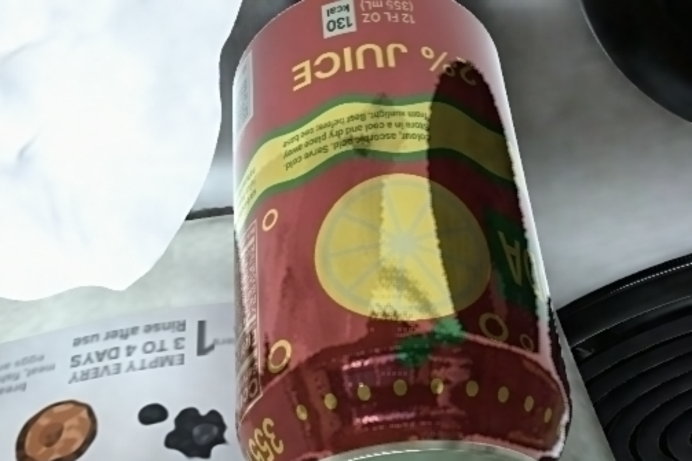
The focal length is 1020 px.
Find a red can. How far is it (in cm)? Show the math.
Position in the image: (381, 165)
Edges: (233, 283), (545, 280)
Apparent span = √((545 - 233)² + (283 - 280)²) = 312 px
Real span ≈ 6.2 cm
Depth = focal length × real span / apparent span = 1020 × 6.2 / 312 = 20.3 cm
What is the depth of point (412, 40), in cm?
21.8
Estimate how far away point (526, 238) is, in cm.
20.3
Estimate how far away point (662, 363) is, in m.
0.37
